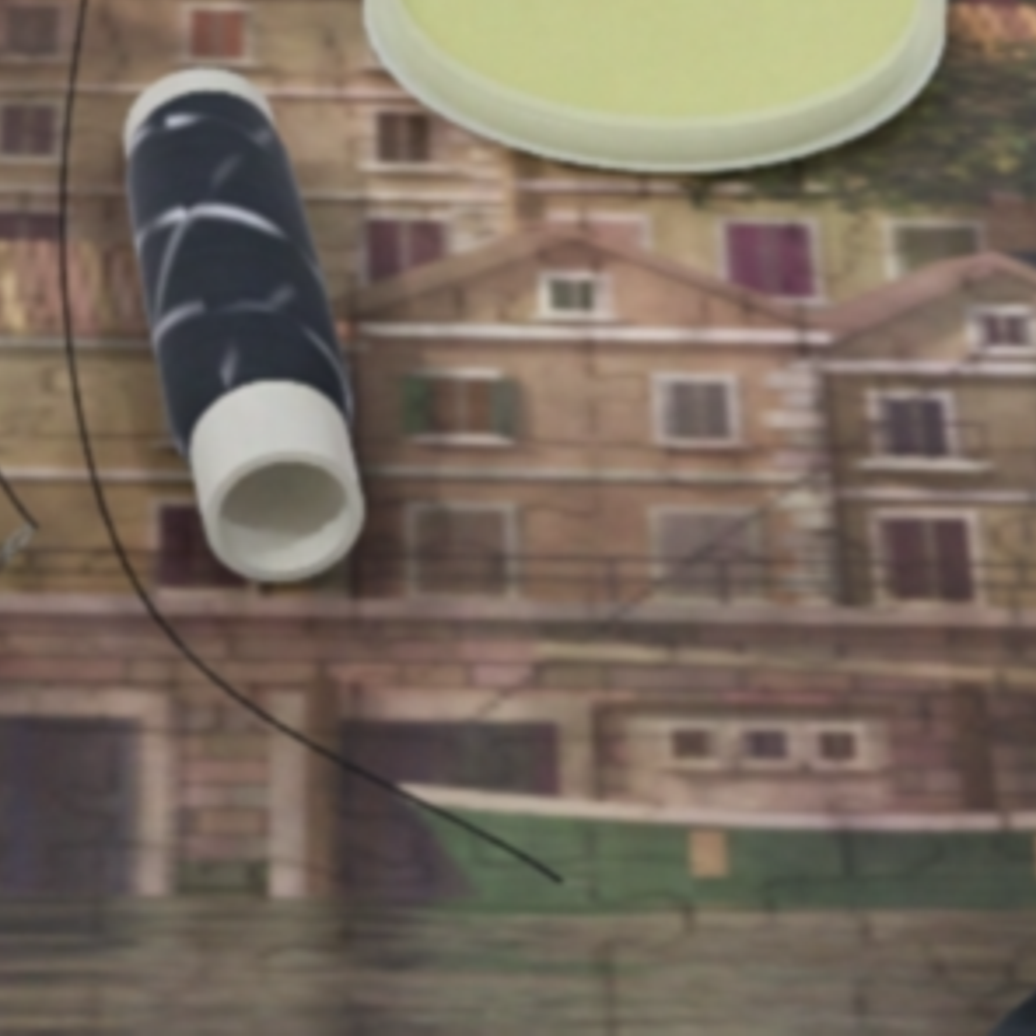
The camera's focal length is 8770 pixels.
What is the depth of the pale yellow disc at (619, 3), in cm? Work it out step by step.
True size ≈ 4.7 cm
Endpoints: (364, 3), (945, 3)
Size in pixels = 945 - 364 = 581 px
Distance = focal length × true size / size in pixels = 8770 × 4.7 / 581 = 70.9 cm
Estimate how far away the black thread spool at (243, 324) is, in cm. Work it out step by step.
True size ≈ 1.3 cm
Endpoints: (154, 343), (331, 306)
Size in pixels = √((331 - 154)² + (343 - 306)²) = 181 px
Distance = focal length × true size / size in pixels = 8770 × 1.3 / 181 = 63.0 cm
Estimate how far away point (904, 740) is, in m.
0.63
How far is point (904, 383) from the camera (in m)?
0.67
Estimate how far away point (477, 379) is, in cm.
66.7
